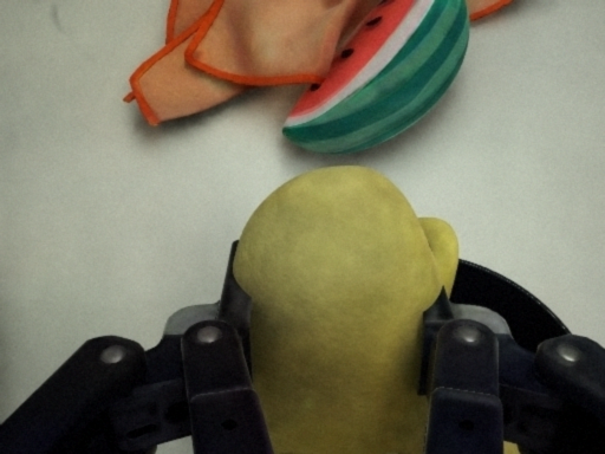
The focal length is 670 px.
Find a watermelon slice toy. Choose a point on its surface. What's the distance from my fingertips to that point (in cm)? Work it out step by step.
Where the fingertips would meet: at (329, 267), depth ≈ 18.2 cm
Watermelon slice toy: at (381, 59), depth ≈ 32.0 cm
Ahead = object depth - fingertip depth = 32.0 - 18.2 = 13.8 cm
Right of the fingertips ≈ 3.0 cm
Down from the fingertips ≈ -9.1 cm
Total distance = sqrt(ahead^2 + right^2 + down^2) = sqrt(13.8^2 + 3.0^2 + (-9.1)^2) = 16.8 cm
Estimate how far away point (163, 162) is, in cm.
35.4
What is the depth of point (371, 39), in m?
0.33
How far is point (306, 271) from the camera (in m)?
0.14
